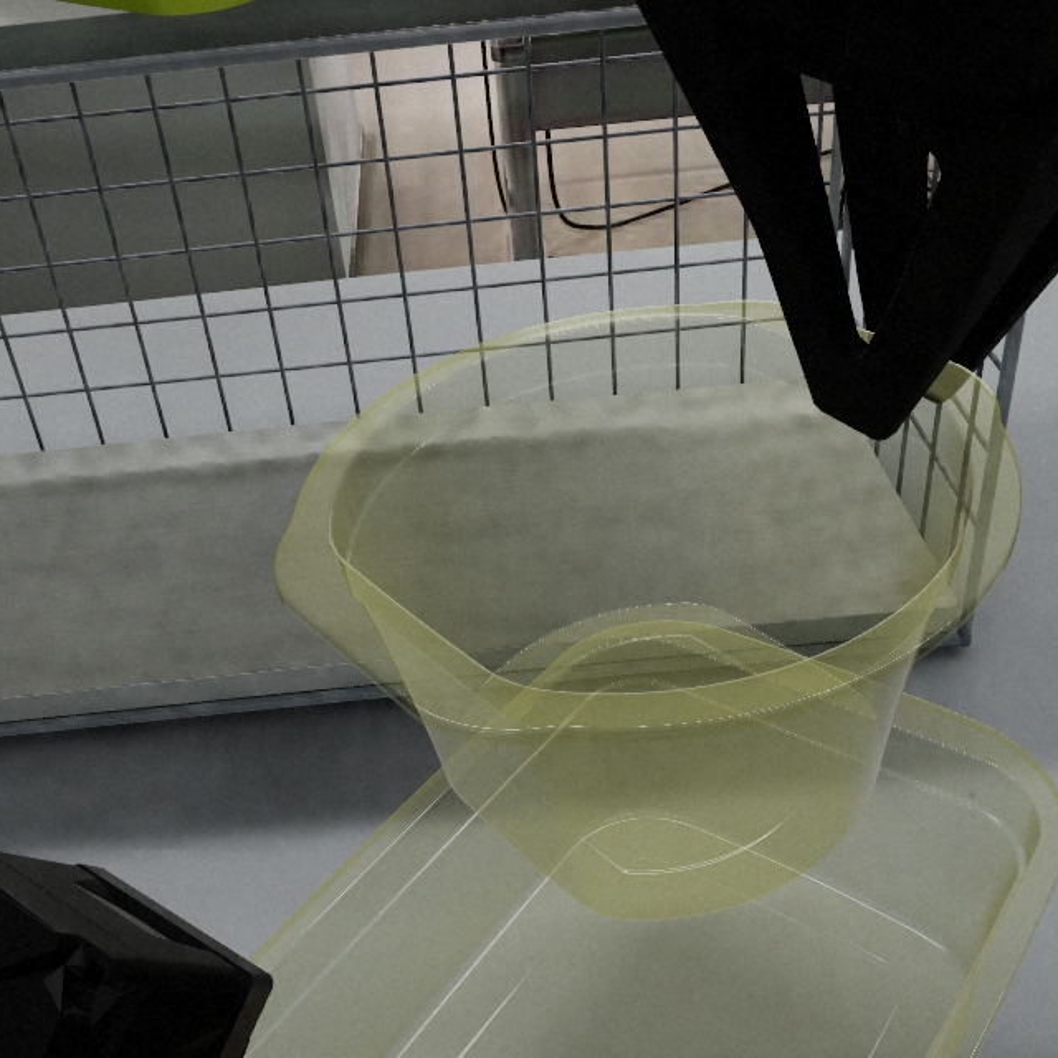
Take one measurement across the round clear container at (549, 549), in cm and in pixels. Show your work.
True size ≈ 9.7 cm
Edges: (372, 401), (897, 709)
Apparent size = √((897 − 372)² + (709 − 401)²) = 609 px
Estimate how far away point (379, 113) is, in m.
0.44
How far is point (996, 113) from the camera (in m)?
0.14
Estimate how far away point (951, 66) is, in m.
0.13
